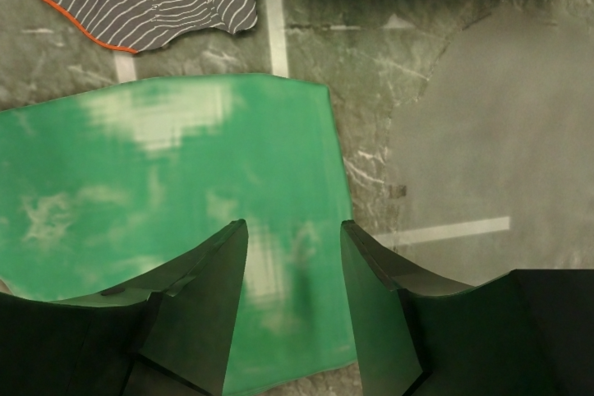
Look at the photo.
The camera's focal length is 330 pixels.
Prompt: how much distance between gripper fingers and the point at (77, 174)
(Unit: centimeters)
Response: The fingertips are 16.3 centimeters from the point at (77, 174).

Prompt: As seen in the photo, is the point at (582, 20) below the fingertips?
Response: No.

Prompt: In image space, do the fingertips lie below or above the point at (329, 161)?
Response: The fingertips appear below the point at (329, 161) in the camera image.

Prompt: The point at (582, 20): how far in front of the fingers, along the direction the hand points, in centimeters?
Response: About 19.1 centimeters, forward only.

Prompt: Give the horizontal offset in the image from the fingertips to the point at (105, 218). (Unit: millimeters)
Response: Something like 130 millimeters left.

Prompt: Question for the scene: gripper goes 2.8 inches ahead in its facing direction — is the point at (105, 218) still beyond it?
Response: No.

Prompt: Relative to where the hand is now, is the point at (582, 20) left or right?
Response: Right!

